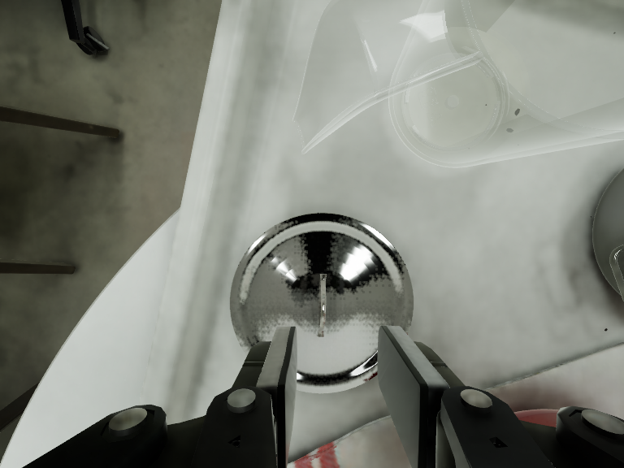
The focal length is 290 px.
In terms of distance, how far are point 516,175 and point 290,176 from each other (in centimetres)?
12.2

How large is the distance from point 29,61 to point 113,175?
1.333ft

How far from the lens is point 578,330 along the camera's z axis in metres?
0.16

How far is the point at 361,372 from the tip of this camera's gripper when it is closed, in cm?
7.2

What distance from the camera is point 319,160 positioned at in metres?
0.15

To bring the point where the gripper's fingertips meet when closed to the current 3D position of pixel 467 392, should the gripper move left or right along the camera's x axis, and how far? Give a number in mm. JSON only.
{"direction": "right", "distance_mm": 21}

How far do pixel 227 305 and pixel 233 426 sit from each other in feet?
0.38

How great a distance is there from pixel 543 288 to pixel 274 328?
150 millimetres

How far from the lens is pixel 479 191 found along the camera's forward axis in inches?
6.13

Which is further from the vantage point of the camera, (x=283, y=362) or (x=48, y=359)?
(x=48, y=359)

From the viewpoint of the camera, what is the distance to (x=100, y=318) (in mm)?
165

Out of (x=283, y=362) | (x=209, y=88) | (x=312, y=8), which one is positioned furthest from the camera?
(x=312, y=8)

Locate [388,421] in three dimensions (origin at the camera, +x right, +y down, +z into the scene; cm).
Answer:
(4.2, 10.4, 15.9)

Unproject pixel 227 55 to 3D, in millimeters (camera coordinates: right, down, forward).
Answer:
(-36, -77, 124)

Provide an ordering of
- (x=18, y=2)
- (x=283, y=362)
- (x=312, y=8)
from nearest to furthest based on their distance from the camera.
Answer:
(x=283, y=362) < (x=312, y=8) < (x=18, y=2)

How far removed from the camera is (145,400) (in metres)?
0.13

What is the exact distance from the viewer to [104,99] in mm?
859

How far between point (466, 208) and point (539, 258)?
4.9 centimetres

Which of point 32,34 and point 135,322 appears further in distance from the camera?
point 32,34

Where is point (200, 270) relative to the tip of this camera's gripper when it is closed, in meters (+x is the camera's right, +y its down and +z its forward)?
(-0.061, -0.025, 0.036)

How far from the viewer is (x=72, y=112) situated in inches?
33.88

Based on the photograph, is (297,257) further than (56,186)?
No

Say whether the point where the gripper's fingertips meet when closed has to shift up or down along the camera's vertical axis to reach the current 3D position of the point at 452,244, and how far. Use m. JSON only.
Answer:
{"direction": "up", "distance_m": 0.036}

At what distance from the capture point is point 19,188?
87.4cm

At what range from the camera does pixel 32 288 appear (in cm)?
89.4

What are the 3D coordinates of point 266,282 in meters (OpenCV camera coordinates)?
(-0.025, 0.026, 0.157)

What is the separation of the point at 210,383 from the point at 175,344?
4.3cm
